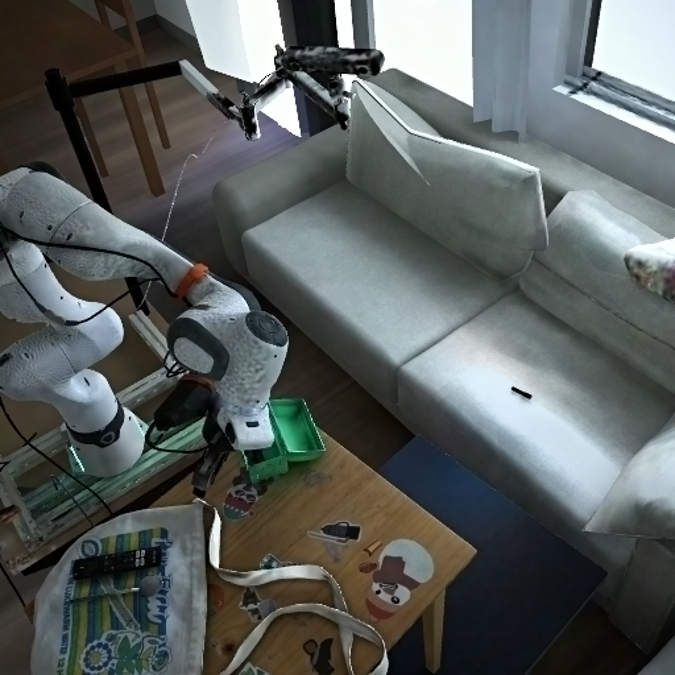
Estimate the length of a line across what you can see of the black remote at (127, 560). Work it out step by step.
Physical span ~ 15.6 cm
Edges: (72, 570), (161, 555)
Apparent span = sqrt((161 - 72)**2 + (570 - 555)**2) = 90 px
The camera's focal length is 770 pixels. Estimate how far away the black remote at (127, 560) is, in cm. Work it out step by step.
Distance = focal length * physical span / apparent span = 770 * 15.6 / 90 = 133.5 cm
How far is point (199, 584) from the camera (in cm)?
130.0
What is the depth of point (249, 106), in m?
1.40
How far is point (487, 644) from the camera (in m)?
1.72
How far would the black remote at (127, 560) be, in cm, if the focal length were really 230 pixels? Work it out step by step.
Distance = focal length * physical span / apparent span = 230 * 15.6 / 90 = 39.9 cm
